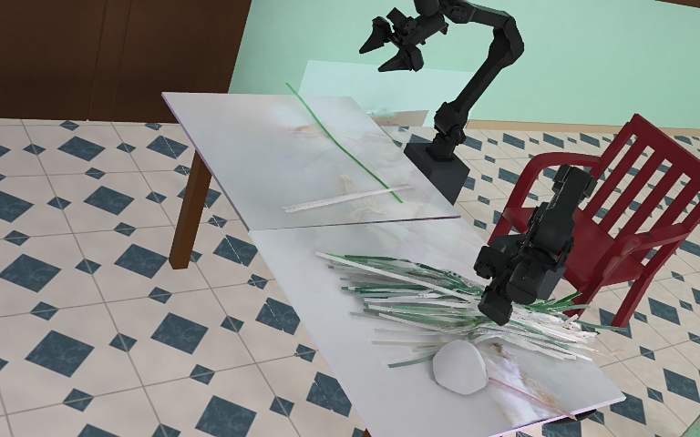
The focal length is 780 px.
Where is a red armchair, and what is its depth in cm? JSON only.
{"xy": [602, 263], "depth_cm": 239.2}
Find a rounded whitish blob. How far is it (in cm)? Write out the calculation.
Location: (458, 360)
Edge pixels: (446, 344), (471, 393)
Span in pixels = √((471 − 446)² + (393 − 344)²) = 55 px
Real span ≈ 10.9 cm
Depth = focal length × real span ÷ span in pixels = 780 × 10.9 ÷ 55 = 154.6 cm
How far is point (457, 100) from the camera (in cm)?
215.7
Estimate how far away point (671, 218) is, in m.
2.564
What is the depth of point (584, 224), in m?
2.742
